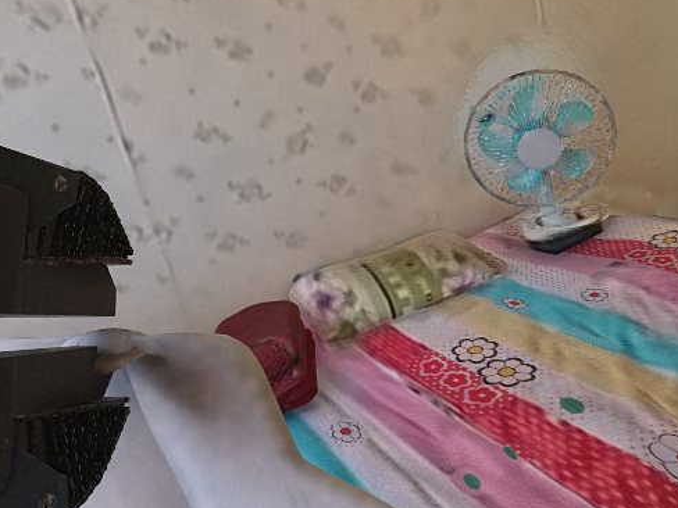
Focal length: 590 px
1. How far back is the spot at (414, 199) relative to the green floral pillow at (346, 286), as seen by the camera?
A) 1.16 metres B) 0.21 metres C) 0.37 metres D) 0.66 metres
B) 0.21 metres
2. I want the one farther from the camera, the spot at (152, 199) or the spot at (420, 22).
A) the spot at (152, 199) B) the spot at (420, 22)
B) the spot at (420, 22)
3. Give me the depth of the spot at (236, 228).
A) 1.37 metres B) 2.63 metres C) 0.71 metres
A) 1.37 metres
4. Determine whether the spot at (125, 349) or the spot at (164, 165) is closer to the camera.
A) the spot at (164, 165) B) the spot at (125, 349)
B) the spot at (125, 349)
